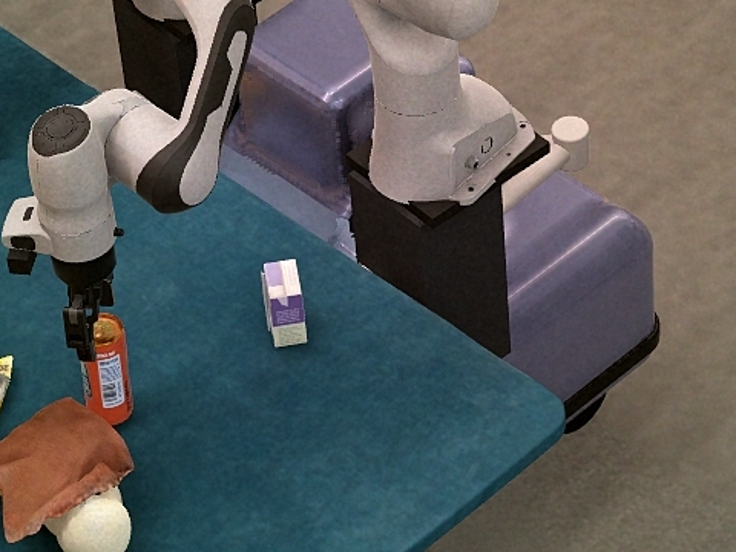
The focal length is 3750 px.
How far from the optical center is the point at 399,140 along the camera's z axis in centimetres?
473.8

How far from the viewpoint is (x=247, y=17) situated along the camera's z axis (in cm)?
425.6

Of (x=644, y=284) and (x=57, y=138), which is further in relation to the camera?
(x=644, y=284)

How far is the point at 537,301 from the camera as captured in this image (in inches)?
203.14

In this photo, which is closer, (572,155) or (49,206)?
(49,206)

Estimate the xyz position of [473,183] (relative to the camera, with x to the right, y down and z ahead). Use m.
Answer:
(0.134, -0.119, 4.798)

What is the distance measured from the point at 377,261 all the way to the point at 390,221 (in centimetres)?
10.2

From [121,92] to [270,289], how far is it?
38.8 centimetres

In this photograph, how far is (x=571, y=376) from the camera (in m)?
5.281

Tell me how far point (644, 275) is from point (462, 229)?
52.5 centimetres

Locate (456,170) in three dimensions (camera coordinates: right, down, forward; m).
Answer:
(0.112, -0.134, 4.771)

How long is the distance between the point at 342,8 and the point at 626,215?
527 millimetres

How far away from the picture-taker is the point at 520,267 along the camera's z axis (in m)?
5.198

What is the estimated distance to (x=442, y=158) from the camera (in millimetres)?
4744

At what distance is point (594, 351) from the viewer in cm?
529.4

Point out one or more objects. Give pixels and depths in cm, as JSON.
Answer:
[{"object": "reddish brown cloth", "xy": [34, 474], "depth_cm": 439.5}, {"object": "purple carton", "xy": [278, 284], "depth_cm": 459.8}]

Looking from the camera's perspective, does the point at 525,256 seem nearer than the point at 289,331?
No

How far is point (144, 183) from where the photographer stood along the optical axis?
13.979 feet
